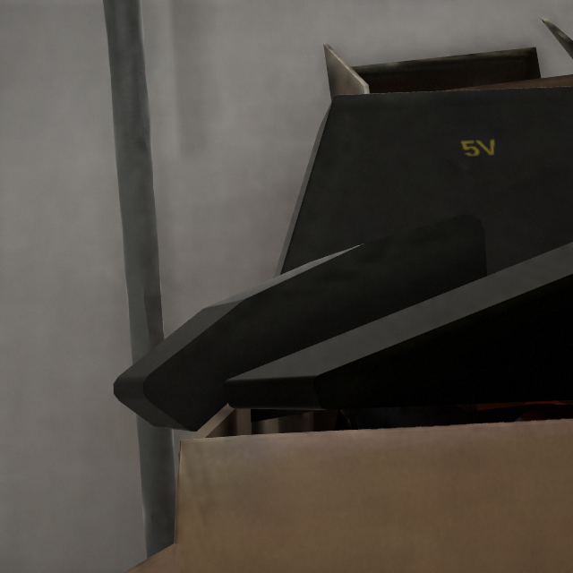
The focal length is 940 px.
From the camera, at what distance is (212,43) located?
26.47 inches

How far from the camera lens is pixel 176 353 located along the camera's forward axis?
0.270m

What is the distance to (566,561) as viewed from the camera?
19.4 centimetres

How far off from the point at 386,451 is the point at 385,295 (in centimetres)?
7.1

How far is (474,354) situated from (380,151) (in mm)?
166

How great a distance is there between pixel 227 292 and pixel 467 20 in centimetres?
26.0

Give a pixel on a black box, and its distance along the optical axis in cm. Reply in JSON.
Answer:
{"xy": [525, 308], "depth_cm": 20.4}

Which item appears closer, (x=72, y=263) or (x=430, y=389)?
(x=430, y=389)

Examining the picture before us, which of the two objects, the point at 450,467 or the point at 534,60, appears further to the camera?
the point at 534,60

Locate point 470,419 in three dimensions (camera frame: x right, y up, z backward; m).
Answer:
(0.077, -0.055, -0.393)

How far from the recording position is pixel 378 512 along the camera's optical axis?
19.7 centimetres

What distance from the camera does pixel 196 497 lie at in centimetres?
19.9

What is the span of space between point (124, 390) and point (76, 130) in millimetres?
429

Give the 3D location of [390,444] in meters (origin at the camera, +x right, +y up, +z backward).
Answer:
(0.022, -0.034, -0.201)

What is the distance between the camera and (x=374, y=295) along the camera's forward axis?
264 mm

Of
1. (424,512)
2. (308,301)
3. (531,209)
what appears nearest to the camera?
(424,512)

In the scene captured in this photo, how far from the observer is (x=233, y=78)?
0.674 metres

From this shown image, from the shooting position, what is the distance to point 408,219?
0.345 m
